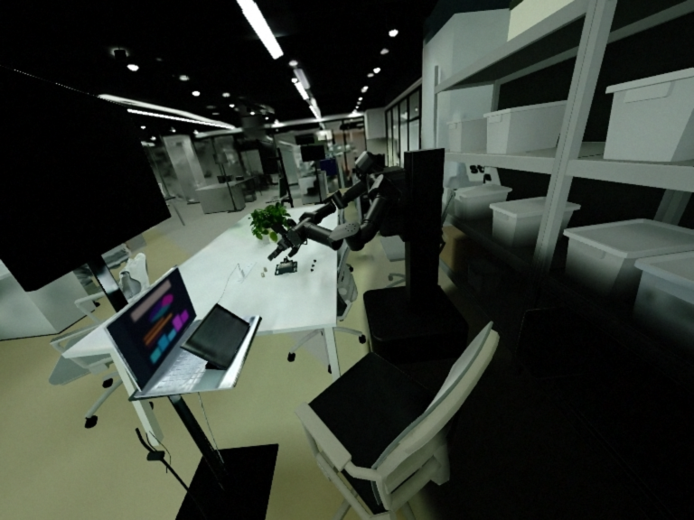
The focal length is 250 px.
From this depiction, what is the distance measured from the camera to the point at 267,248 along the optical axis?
6.386 ft

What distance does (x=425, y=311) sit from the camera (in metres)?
1.68

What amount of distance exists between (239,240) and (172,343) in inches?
60.91

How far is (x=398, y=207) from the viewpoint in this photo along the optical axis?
4.297ft

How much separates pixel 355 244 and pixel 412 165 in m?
0.58

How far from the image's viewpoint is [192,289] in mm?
1461

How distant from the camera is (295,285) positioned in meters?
1.36

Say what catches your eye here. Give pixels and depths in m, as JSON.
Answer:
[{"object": "tablet", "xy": [202, 343], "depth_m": 0.713}]

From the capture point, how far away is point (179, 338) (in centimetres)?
83.5

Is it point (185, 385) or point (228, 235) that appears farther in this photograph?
point (228, 235)

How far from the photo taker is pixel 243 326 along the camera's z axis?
876 millimetres

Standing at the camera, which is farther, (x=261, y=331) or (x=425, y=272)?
(x=425, y=272)

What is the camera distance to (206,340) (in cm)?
72.8

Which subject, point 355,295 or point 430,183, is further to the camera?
point 355,295

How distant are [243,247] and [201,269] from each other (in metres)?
0.39

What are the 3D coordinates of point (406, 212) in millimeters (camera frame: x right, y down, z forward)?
(327, -262, 1359)

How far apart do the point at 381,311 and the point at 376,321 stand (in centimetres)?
11.1

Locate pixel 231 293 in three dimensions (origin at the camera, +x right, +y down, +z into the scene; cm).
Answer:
(-63.6, 18.7, 135.7)
